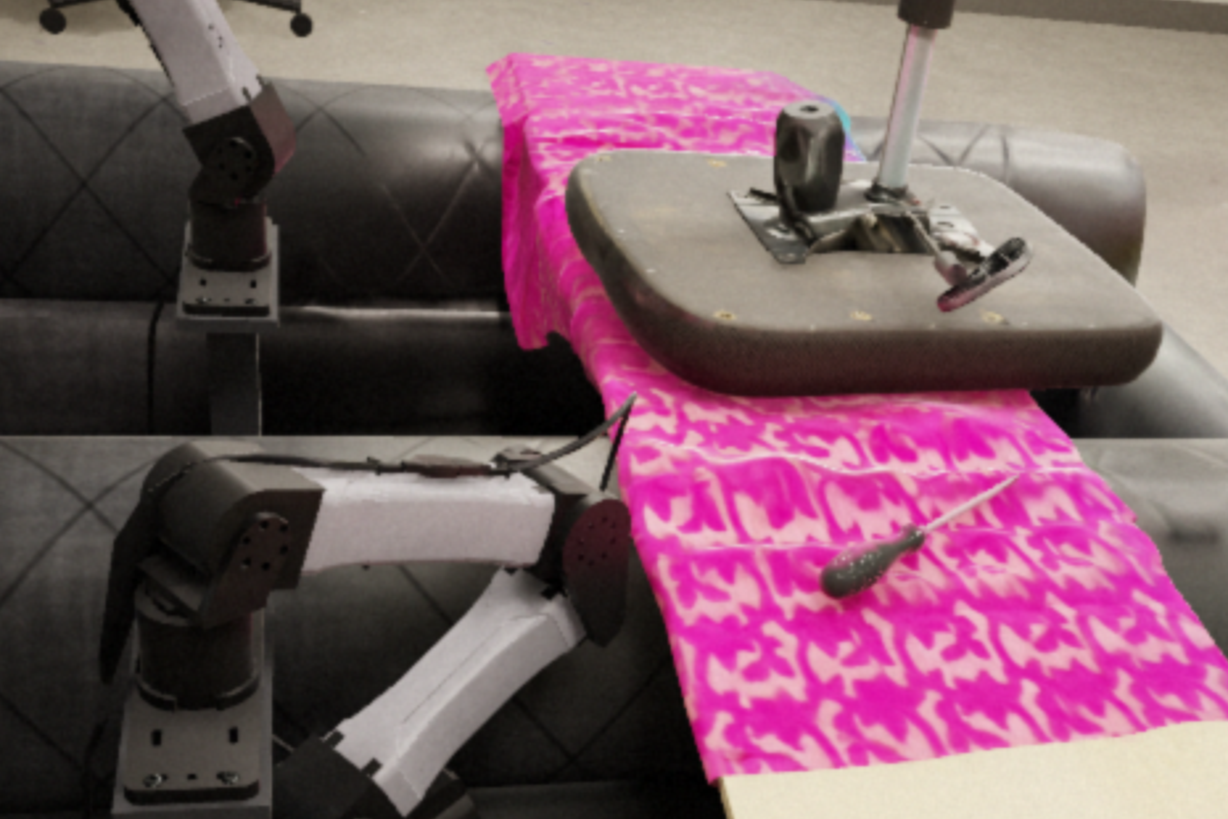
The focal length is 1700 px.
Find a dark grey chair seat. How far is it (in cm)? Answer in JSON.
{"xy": [735, 313], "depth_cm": 138.7}
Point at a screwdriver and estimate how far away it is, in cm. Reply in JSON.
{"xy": [870, 561], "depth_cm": 116.8}
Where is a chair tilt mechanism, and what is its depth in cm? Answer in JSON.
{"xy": [785, 215], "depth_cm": 156.0}
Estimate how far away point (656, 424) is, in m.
1.359
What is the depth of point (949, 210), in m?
1.693
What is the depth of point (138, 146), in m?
1.897
